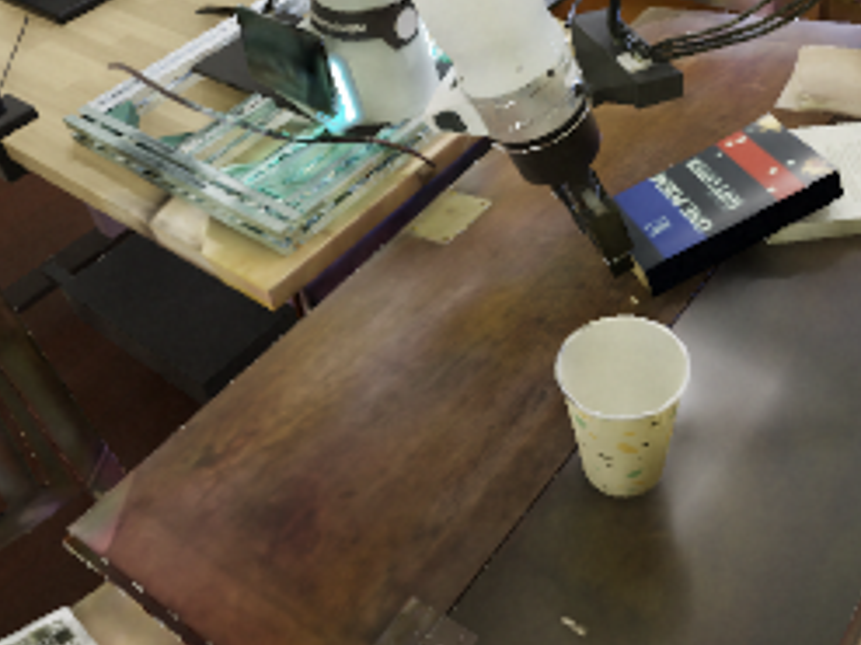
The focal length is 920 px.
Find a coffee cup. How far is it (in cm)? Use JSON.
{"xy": [618, 437], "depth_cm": 60.2}
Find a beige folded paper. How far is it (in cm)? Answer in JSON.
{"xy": [817, 78], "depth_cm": 99.6}
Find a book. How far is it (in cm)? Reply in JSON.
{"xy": [695, 224], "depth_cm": 81.1}
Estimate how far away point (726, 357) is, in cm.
74.9
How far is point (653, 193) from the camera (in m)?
0.86
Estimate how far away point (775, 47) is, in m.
1.10
